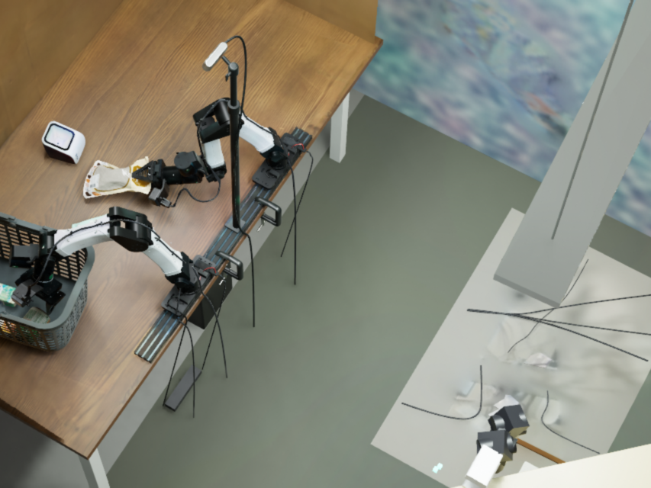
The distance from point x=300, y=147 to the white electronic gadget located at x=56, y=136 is 0.75 meters.
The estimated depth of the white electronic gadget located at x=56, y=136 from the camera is 4.72 meters.
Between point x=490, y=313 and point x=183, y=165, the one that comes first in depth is point x=183, y=165.
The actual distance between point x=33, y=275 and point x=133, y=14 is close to 1.11 meters.
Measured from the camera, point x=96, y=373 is 4.41 meters away.
